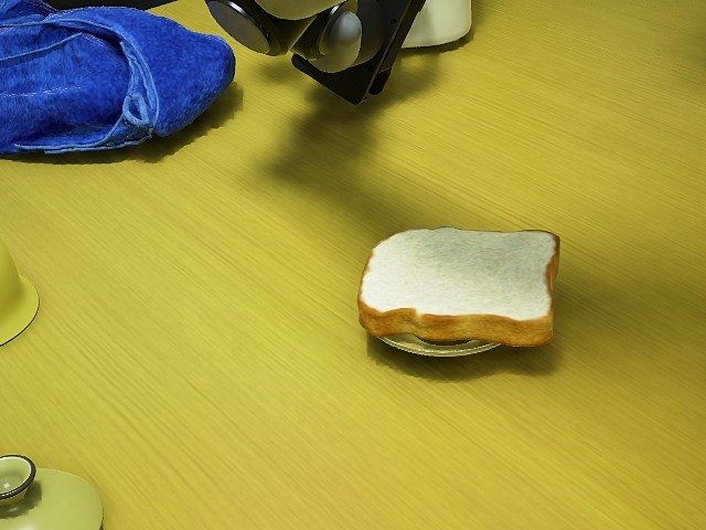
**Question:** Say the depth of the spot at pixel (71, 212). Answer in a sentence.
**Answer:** By my estimate, the spot at pixel (71, 212) is 30.3 inches from the camera.

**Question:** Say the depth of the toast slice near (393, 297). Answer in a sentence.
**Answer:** The image puts the toast slice near (393, 297) at a depth of 23.2 inches.

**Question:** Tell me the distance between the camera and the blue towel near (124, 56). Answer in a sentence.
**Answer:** The image puts the blue towel near (124, 56) at a depth of 32.6 inches.

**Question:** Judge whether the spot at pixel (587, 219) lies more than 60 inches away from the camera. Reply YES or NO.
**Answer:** NO.

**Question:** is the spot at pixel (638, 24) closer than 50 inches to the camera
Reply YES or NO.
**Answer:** YES.

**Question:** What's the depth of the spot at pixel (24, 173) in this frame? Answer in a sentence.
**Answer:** The distance between the camera and the spot at pixel (24, 173) comes out to 32.4 inches.

